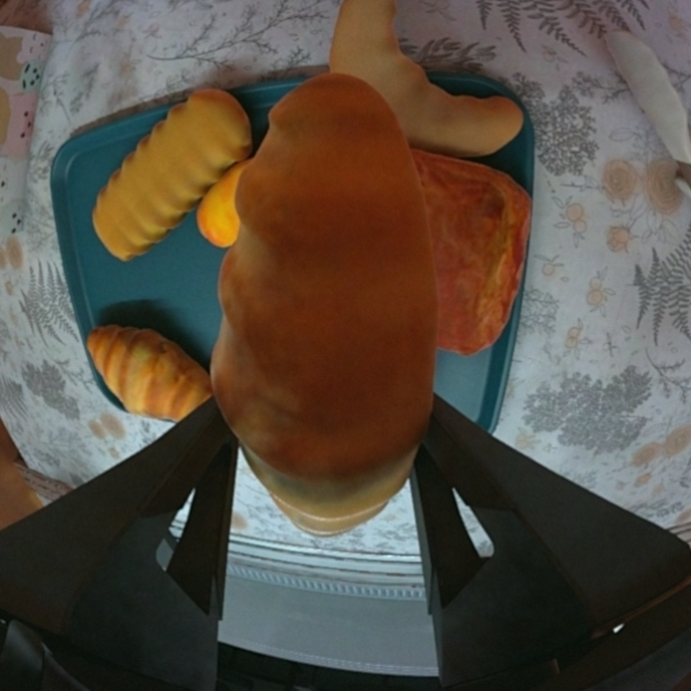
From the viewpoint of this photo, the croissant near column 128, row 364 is 0.253 m away.
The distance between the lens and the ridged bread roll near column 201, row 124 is 0.170 m.
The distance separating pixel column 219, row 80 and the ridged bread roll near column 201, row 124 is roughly 0.063 m.
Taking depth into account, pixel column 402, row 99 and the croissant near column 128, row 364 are 0.258 m apart.
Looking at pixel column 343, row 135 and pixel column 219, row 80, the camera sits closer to pixel column 343, row 135.
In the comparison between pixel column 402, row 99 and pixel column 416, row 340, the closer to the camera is pixel column 416, row 340.
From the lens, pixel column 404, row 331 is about 0.064 m away.
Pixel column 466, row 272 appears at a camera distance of 0.183 m.
